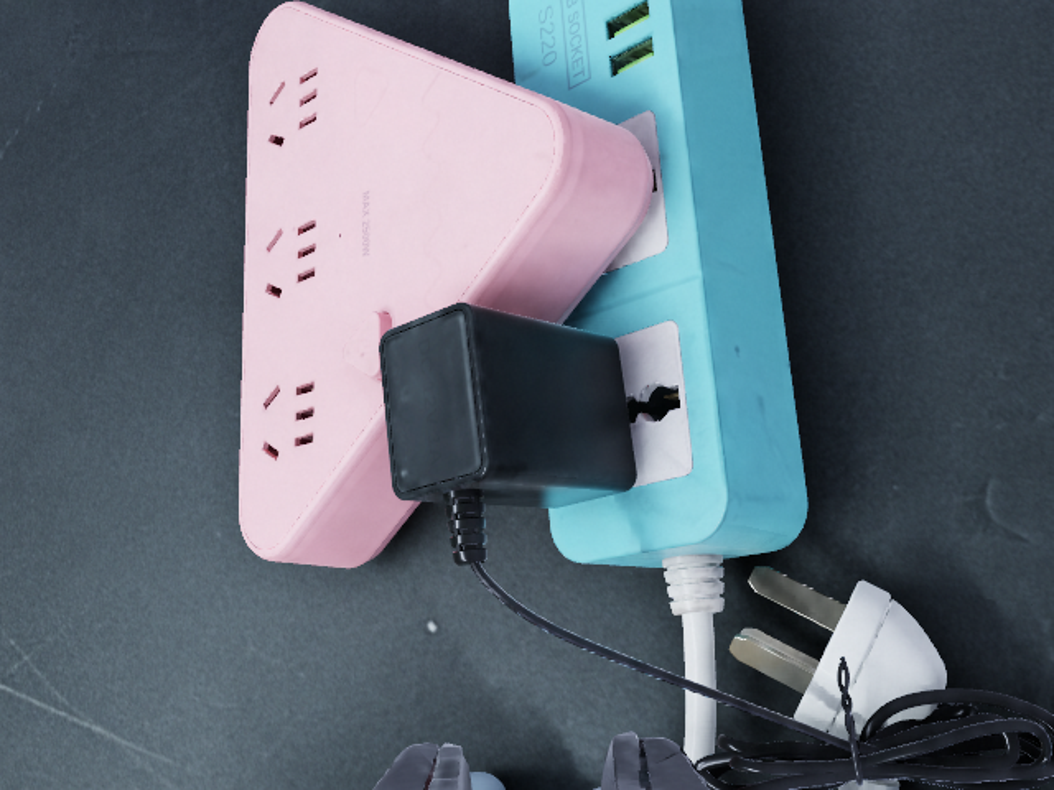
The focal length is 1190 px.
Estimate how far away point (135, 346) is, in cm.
36.2
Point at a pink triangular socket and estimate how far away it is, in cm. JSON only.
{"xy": [392, 196], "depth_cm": 27.6}
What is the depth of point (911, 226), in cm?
28.4
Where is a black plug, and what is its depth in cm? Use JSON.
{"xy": [542, 407], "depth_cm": 23.5}
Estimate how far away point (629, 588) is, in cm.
29.1
